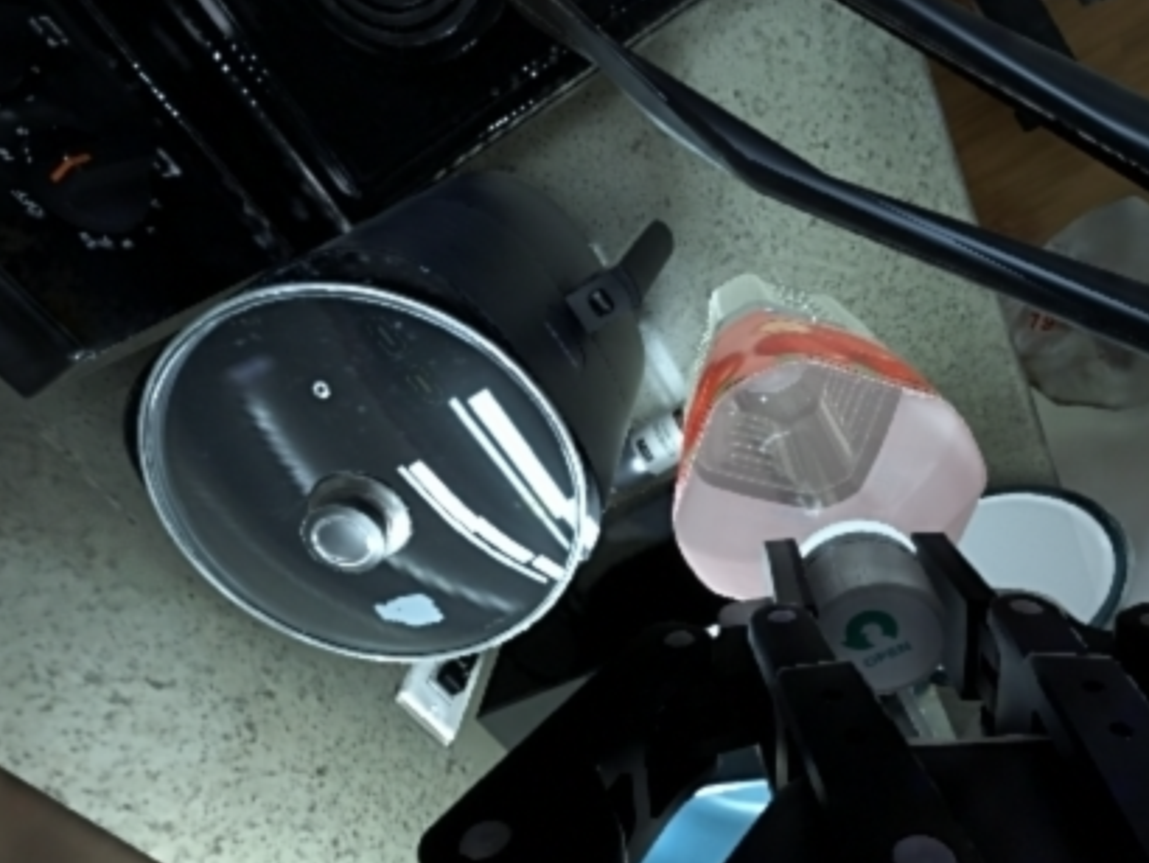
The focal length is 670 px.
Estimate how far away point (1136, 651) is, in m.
0.108
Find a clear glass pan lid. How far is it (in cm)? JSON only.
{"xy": [446, 530], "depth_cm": 41.0}
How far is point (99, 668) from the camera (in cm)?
38.7
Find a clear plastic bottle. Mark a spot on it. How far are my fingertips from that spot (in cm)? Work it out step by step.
Where the fingertips would meet: at (856, 576), depth: about 16.6 cm
Clear plastic bottle: at (839, 441), depth: about 17.2 cm
Forward = object depth - fingertip depth = 17.2 - 16.6 = 0.6 cm
Right of the fingertips: about -0.1 cm
Down from the fingertips: about -3.3 cm
Straight-line distance = sqrt(forward^2 + right^2 + down^2) = sqrt(0.6^2 + (-0.1)^2 + (-3.3)^2) = 3.4 cm
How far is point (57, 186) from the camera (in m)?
0.333
